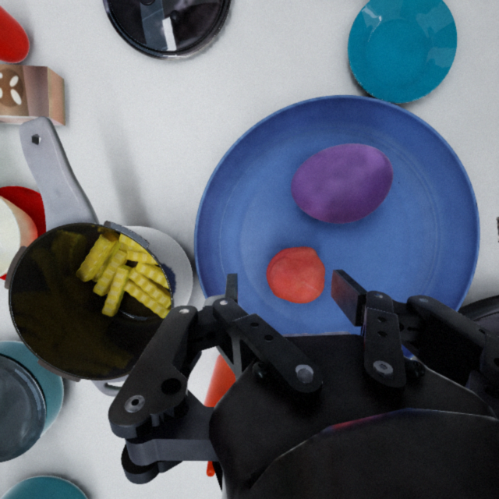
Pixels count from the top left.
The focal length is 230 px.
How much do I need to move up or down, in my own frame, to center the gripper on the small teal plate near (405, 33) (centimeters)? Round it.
20 cm up in the tool frame.
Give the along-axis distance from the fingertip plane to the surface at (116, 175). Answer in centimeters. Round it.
Roughly 9 cm ahead of the tips.
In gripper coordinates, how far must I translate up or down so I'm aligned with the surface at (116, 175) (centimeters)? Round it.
It's 7 cm up in the gripper's frame.
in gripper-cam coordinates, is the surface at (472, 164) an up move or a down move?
Up, in the camera frame.
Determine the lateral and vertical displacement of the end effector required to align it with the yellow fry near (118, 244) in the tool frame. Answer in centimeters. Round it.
Shift 15 cm left and 1 cm up.
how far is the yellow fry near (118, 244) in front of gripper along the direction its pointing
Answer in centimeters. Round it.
6 cm ahead.
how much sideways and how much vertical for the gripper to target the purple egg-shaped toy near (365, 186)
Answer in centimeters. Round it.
It needs 6 cm right and 6 cm up.
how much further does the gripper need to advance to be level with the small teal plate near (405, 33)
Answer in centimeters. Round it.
I'd say 11 cm.
